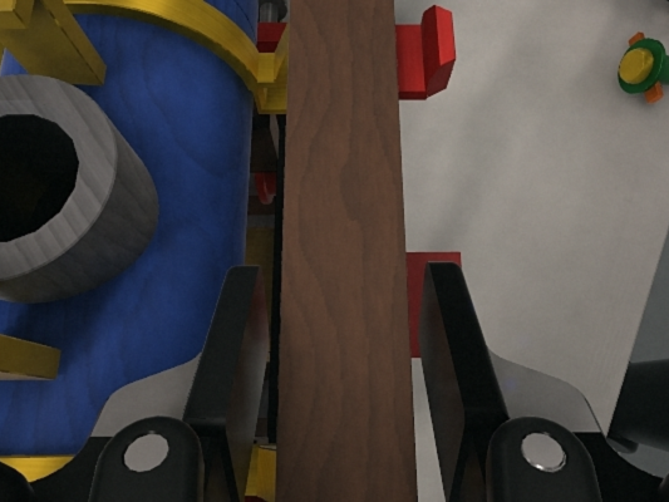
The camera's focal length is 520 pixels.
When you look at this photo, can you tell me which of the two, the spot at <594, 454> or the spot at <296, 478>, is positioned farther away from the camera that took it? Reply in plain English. For the spot at <594, 454> versus the spot at <296, 478>, the deeper object is the spot at <296, 478>.
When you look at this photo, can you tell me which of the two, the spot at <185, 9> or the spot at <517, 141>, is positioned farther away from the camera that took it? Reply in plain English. For the spot at <185, 9> versus the spot at <517, 141>, the deeper object is the spot at <517, 141>.
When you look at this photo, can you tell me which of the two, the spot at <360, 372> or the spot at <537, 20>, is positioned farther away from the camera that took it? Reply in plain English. For the spot at <360, 372> versus the spot at <537, 20>, the deeper object is the spot at <537, 20>.
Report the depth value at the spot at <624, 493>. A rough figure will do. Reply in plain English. Seen from the camera, the spot at <624, 493> lies at a depth of 6 cm.
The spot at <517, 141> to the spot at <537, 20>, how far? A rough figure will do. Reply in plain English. Going straight from the spot at <517, 141> to the spot at <537, 20> covers 11 cm.
